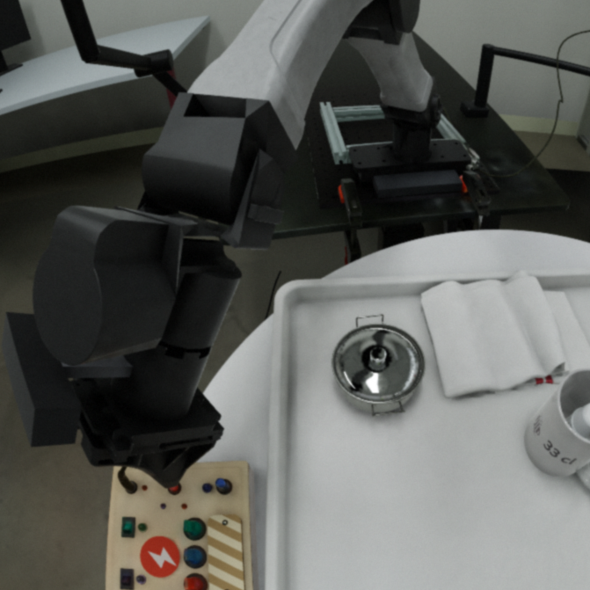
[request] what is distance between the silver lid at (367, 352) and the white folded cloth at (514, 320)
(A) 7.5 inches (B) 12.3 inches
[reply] (A)
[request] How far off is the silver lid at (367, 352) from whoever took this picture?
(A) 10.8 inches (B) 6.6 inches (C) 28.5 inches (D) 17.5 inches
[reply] (D)
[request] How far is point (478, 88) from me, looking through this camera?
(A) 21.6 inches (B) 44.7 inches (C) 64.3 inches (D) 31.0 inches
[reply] (D)
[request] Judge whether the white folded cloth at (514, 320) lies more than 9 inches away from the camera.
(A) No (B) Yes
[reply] (B)
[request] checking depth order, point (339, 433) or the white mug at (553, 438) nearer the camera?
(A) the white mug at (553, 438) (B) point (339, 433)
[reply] (A)
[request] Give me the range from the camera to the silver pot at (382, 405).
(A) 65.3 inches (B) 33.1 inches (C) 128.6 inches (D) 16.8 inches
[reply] (D)
